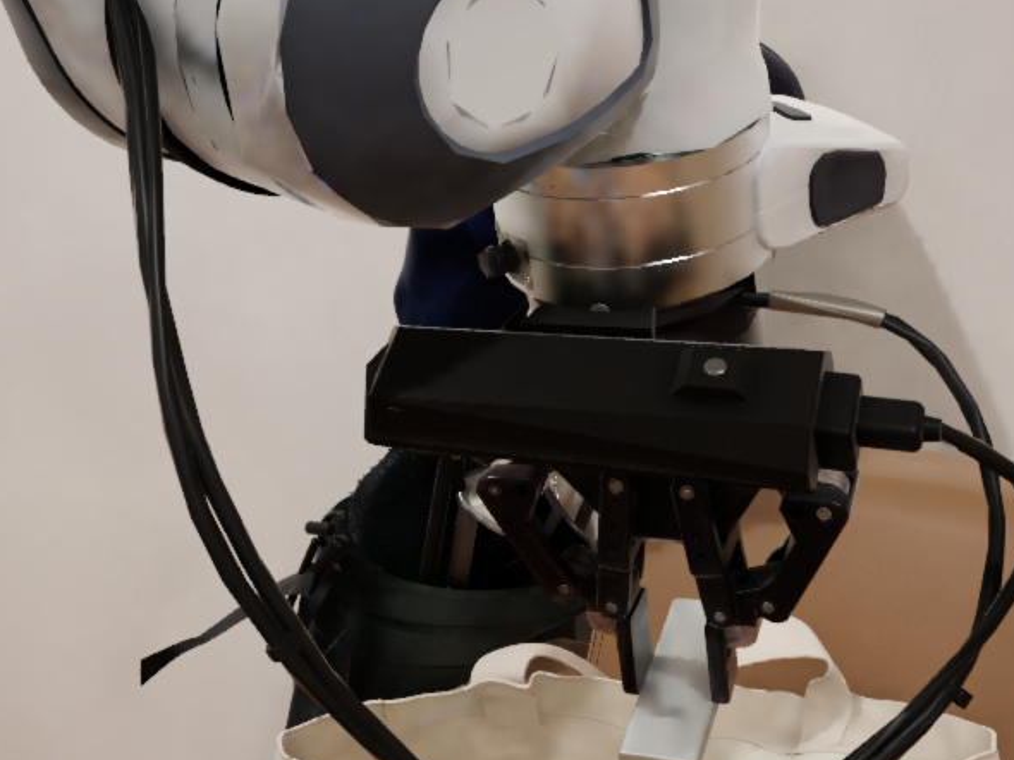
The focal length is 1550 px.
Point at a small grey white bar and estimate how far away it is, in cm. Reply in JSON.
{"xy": [660, 721], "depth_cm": 58.1}
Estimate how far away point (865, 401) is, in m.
0.419
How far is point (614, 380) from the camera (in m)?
0.432
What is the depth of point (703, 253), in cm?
45.8
